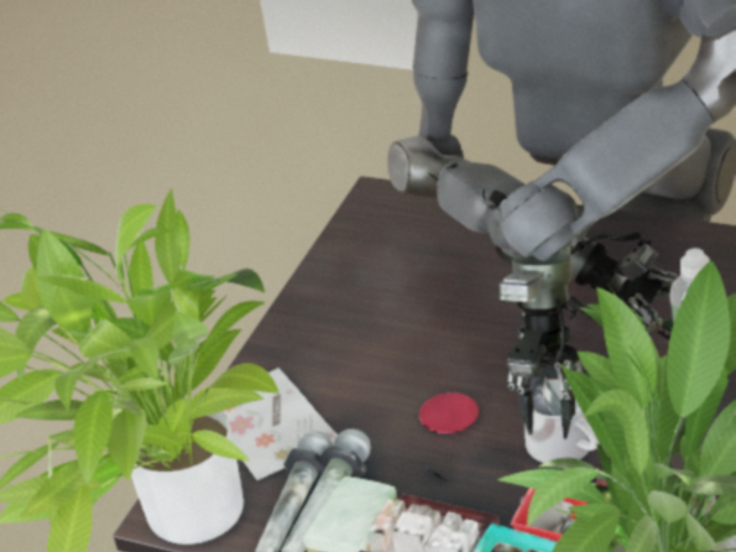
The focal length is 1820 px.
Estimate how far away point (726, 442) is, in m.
2.17
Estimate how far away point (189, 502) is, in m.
2.61
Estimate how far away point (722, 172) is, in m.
3.25
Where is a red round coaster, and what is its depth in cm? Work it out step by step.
Pixel: (439, 413)
Endpoints: (419, 412), (478, 412)
Apparent size = 478 - 419 = 59 px
Physical size: about 8.8 cm
Distance from the camera = focal length * physical size / apparent size = 1820 * 8.8 / 59 = 271.5 cm
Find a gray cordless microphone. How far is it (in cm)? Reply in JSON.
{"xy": [337, 454], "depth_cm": 268.0}
